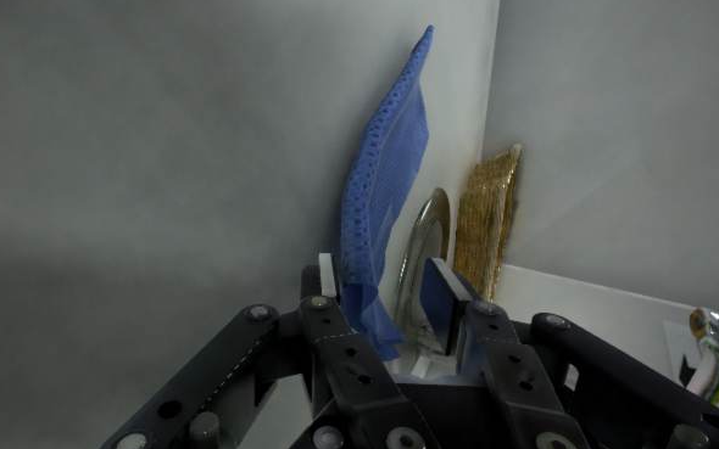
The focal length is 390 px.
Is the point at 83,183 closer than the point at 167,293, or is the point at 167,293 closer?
the point at 83,183

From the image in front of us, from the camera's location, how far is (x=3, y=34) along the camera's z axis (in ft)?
0.21

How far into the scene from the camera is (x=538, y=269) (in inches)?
29.01

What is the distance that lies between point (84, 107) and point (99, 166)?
0.01 meters

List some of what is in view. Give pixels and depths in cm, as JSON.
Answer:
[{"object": "wicker basket", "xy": [485, 246], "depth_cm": 56.9}, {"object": "blue cloth", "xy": [378, 186], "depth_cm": 24.3}]

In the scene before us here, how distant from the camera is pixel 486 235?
0.56 meters

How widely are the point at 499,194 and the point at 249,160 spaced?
43.4cm

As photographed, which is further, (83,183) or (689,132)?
(689,132)

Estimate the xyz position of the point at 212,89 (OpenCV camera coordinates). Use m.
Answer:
(-0.046, -0.042, 0.115)

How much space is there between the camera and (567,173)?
0.63 meters

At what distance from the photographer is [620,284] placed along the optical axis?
27.12 inches

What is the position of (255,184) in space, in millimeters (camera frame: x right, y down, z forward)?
(-40, -15, 143)

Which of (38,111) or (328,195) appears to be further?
(328,195)

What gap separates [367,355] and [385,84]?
0.631 feet

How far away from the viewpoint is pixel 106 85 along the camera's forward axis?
85 millimetres

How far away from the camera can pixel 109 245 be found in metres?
0.09

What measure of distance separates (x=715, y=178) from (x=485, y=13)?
1.225 ft

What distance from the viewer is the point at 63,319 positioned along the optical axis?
87 mm
